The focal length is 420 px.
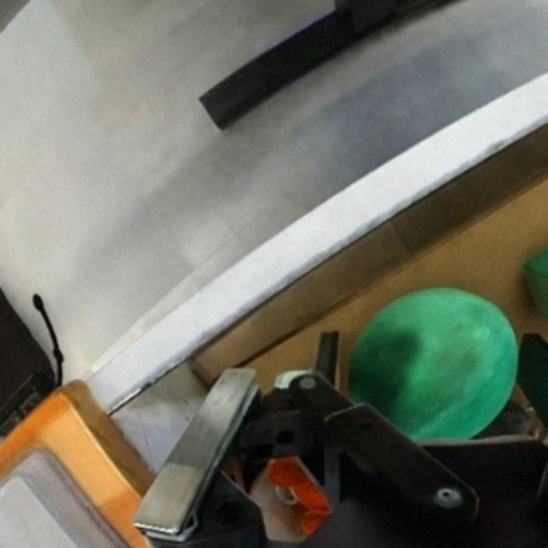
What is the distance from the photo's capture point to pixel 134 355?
126 mm

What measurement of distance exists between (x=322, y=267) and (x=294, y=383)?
0.254 feet

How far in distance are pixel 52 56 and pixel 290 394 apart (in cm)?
95.0

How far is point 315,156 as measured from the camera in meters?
0.663

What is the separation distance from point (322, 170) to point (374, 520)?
0.633 metres

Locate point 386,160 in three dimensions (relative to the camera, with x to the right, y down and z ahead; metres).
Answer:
(0.173, -0.183, 0.641)

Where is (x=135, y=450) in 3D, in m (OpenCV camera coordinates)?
(-0.048, 0.057, 0.130)

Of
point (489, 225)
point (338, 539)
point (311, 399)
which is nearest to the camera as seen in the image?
point (338, 539)

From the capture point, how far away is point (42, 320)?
79.9 centimetres

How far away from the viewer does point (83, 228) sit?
0.759 m

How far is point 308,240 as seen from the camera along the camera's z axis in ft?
0.370

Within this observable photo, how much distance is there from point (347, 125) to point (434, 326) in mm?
588

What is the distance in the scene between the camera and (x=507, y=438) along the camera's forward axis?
8.6 centimetres

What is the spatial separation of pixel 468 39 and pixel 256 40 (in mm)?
361

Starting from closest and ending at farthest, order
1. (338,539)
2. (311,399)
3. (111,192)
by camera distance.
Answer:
(338,539), (311,399), (111,192)

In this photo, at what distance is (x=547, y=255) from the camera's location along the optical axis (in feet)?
0.517

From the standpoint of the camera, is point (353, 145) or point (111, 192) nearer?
point (353, 145)

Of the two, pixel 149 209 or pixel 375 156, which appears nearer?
pixel 375 156

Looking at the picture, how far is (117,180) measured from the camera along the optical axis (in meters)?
0.737

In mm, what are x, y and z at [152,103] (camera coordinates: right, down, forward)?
(-229, -306, 714)

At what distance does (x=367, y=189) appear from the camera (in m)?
0.108

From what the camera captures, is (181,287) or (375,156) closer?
(375,156)

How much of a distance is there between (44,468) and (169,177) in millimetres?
650
